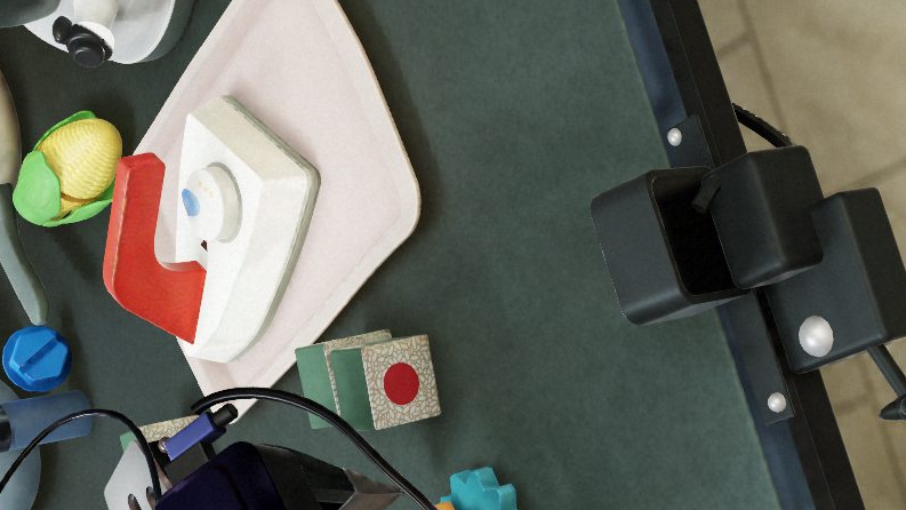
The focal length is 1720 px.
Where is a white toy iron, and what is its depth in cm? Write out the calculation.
Pixel: (255, 184)
Endpoints: (140, 316), (275, 133)
Span in pixels = √((275 − 140)² + (316 − 133)²) = 227 px
True span ≈ 10.6 cm
Depth = focal length × true span / span in pixels = 1720 × 10.6 / 227 = 80.3 cm
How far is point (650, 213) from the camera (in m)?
0.561
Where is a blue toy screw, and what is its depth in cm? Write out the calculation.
Pixel: (29, 353)
Endpoints: (2, 359), (71, 359)
Span in pixels = 71 − 2 = 69 px
True span ≈ 3.8 cm
Depth = focal length × true span / span in pixels = 1720 × 3.8 / 69 = 94.7 cm
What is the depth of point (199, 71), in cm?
81.6
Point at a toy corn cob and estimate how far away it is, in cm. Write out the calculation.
Pixel: (85, 175)
Endpoints: (53, 226), (89, 111)
Span in pixels = √((89 − 53)² + (226 − 111)²) = 121 px
True span ≈ 6.5 cm
Depth = focal length × true span / span in pixels = 1720 × 6.5 / 121 = 92.4 cm
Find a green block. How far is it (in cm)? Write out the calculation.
Pixel: (368, 384)
Endpoints: (337, 392), (435, 374)
Span in pixels = √((435 − 337)² + (392 − 374)²) = 100 px
True span ≈ 4.2 cm
Depth = focal length × true span / span in pixels = 1720 × 4.2 / 100 = 72.2 cm
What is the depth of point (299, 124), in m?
0.772
